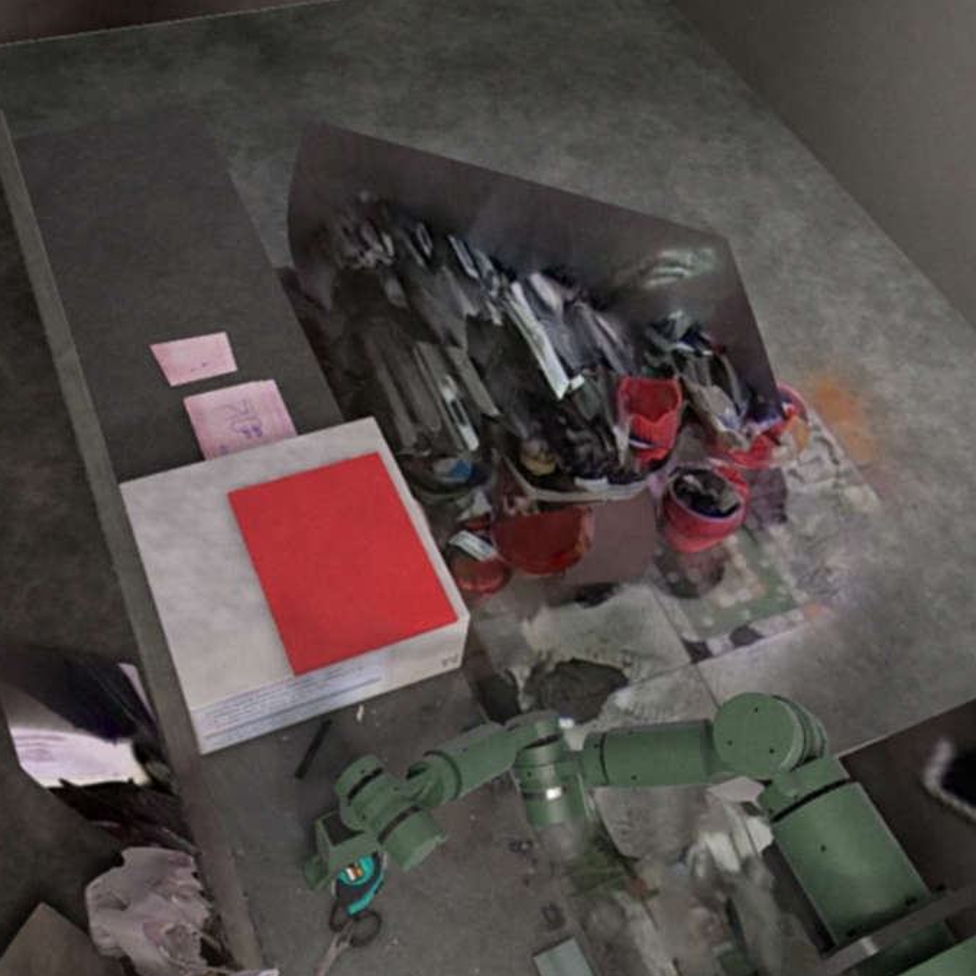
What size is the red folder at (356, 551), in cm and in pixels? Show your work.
Real span ≈ 24.9 cm
Edges: (261, 587), (416, 529)
Span in the image = sqrt((416 - 261)^2 + (587 - 529)^2) = 165 px
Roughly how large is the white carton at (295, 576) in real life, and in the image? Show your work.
Real span ≈ 41.8 cm
Edges: (159, 619), (430, 535)
Span in the image = sqrt((430 - 159)^2 + (619 - 535)^2) = 284 px
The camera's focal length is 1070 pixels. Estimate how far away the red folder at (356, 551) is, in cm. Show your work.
Depth = focal length * real span / span in the image = 1070 * 24.9 / 165 = 161.5 cm
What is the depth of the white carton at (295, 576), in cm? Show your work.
Depth = focal length * real span / span in the image = 1070 * 41.8 / 284 = 157.5 cm
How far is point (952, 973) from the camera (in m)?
0.944
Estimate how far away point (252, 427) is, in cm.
192.7
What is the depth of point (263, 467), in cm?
169.1
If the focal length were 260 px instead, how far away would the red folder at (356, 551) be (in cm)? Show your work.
Depth = focal length * real span / span in the image = 260 * 24.9 / 165 = 39.2 cm
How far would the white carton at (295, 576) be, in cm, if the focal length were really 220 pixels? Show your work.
Depth = focal length * real span / span in the image = 220 * 41.8 / 284 = 32.4 cm
